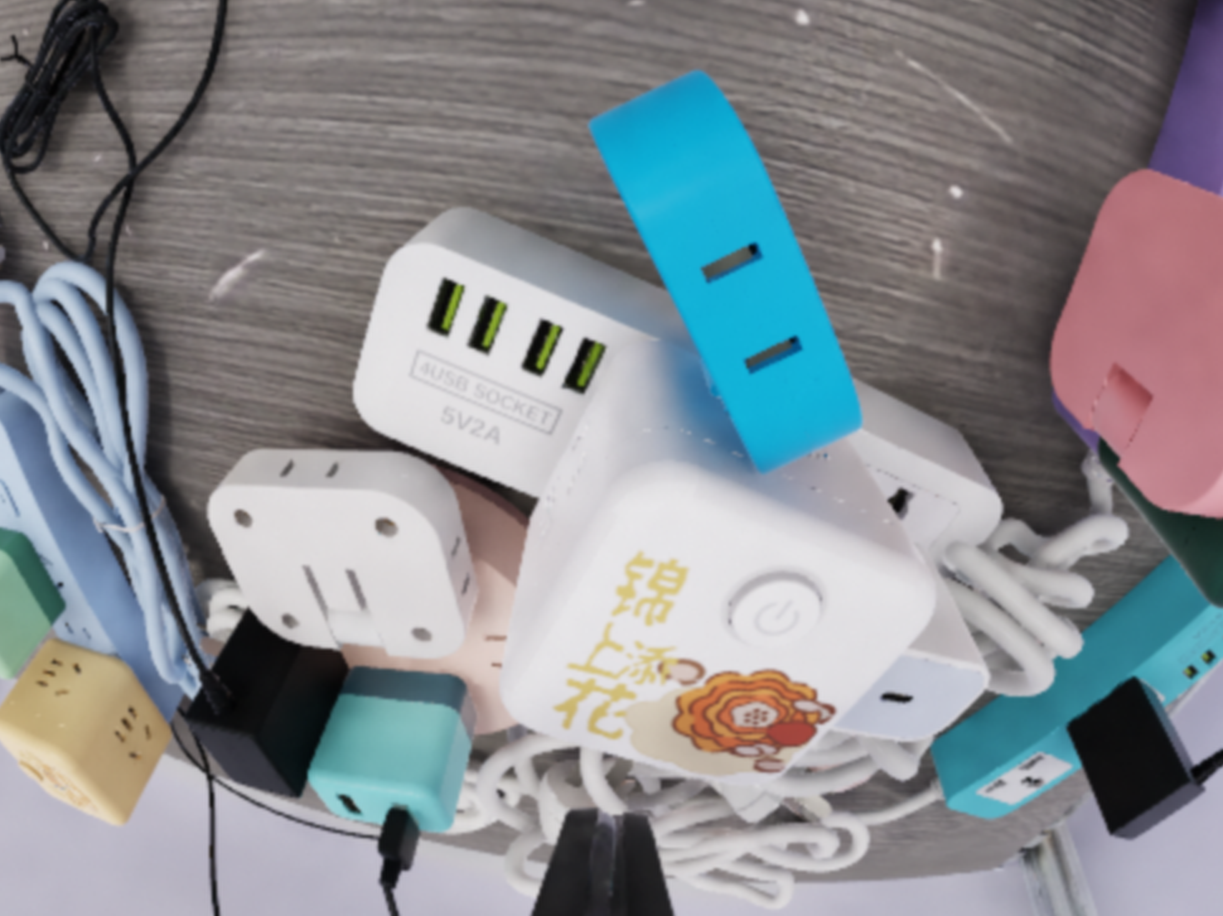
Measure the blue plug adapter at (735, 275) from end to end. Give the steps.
Actual span ≈ 5.1 cm
Edge pixels: (650, 91), (816, 450)
Span in pixels = √((816 - 650)² + (450 - 91)²) = 396 px
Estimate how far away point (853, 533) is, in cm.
9.4
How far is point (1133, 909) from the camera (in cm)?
28.6
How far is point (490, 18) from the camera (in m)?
0.136
